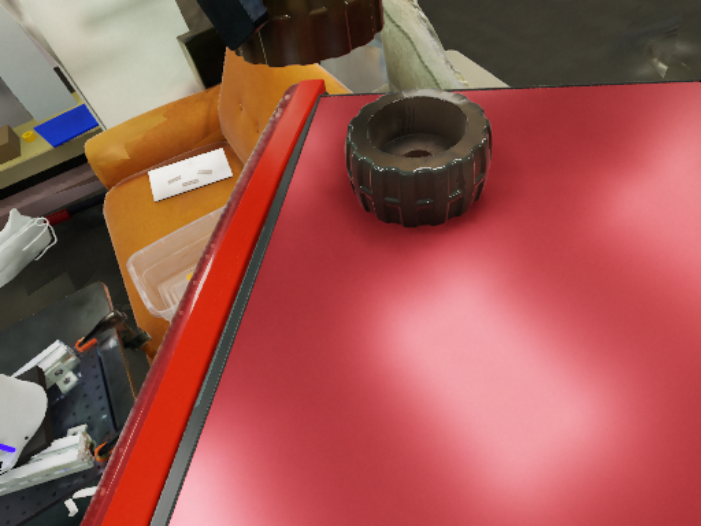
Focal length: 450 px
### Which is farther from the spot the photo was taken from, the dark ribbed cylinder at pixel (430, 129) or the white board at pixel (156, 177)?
the white board

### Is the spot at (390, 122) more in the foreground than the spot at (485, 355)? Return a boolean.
false

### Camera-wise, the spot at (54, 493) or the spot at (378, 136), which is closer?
the spot at (378, 136)

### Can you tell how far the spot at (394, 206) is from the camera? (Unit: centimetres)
17.8 centimetres

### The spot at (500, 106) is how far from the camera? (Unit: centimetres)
23.2 centimetres

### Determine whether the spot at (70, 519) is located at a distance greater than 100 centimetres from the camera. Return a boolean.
false

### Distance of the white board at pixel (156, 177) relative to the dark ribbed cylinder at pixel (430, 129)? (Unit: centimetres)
175.2 centimetres

